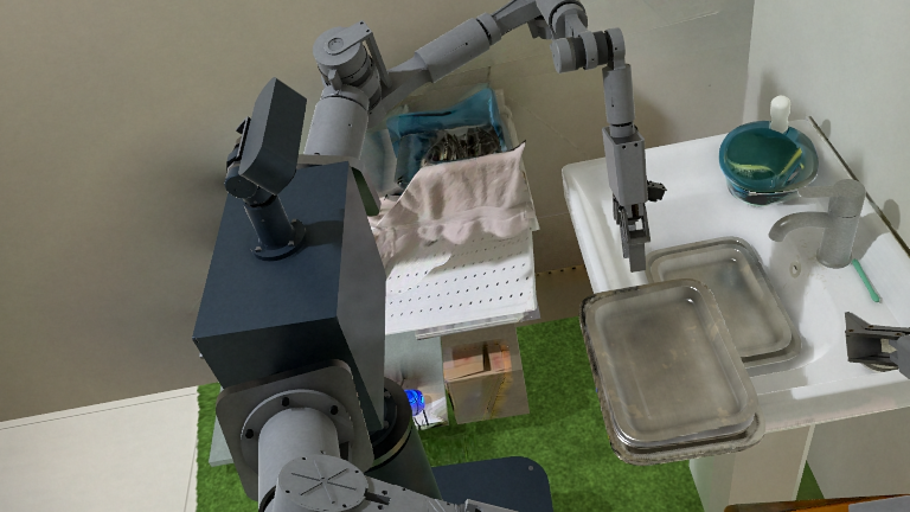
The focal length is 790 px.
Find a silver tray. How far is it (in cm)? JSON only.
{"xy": [703, 383], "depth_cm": 108.3}
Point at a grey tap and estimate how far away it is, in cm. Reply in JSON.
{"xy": [837, 222], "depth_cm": 126.0}
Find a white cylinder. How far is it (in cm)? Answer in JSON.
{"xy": [779, 110], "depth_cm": 138.9}
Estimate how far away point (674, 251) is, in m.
1.512
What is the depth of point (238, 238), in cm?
95.6
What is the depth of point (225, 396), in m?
0.808
